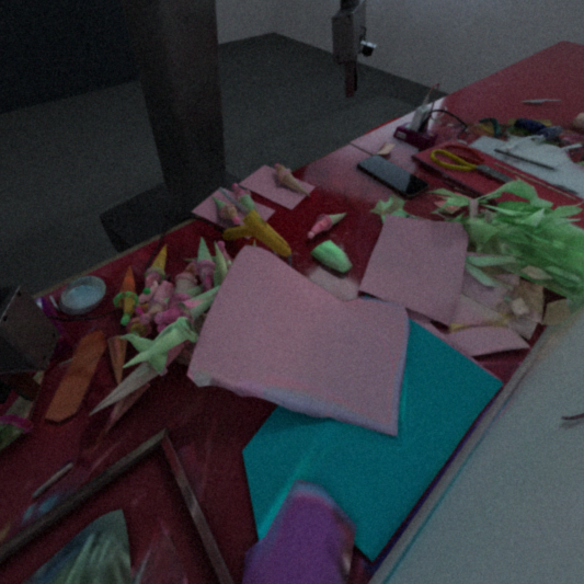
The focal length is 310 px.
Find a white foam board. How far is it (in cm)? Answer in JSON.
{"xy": [533, 156], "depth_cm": 78.4}
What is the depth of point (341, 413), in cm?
40.0
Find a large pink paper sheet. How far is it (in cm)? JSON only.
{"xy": [248, 336], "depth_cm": 39.5}
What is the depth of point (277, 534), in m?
0.32
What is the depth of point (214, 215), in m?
0.65
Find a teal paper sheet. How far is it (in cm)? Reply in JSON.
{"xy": [361, 460], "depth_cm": 37.0}
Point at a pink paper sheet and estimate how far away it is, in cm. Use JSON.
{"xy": [409, 261], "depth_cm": 56.6}
